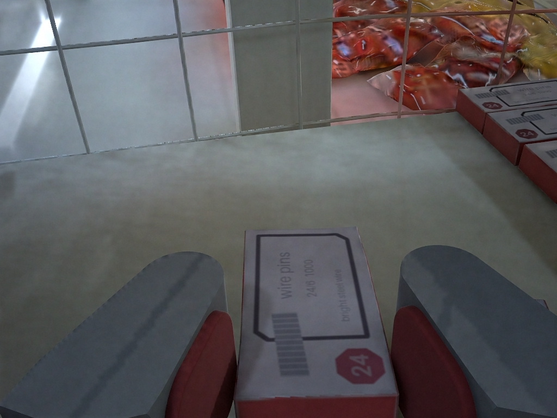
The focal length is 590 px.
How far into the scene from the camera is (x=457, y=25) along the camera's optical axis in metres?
0.51

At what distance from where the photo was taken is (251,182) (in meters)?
0.31

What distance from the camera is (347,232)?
17.9 cm

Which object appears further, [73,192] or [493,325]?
[73,192]

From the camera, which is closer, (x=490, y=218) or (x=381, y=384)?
(x=381, y=384)

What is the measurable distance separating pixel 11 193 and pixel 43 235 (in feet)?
0.16

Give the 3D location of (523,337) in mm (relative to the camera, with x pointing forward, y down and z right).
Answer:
(111, 24, 47)

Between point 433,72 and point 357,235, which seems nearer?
point 357,235

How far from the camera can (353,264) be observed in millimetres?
165

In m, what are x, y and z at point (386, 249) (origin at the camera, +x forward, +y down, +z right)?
(0.257, 0.018, 0.047)

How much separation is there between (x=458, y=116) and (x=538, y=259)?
13.8 centimetres

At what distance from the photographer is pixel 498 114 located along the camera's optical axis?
328 mm

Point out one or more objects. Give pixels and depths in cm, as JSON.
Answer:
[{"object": "wire grid", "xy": [196, 138], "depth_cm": 35.1}]

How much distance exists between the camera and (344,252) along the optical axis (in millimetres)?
171

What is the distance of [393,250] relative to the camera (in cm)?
25.7

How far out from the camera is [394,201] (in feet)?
0.94

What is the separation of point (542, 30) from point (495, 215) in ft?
1.08
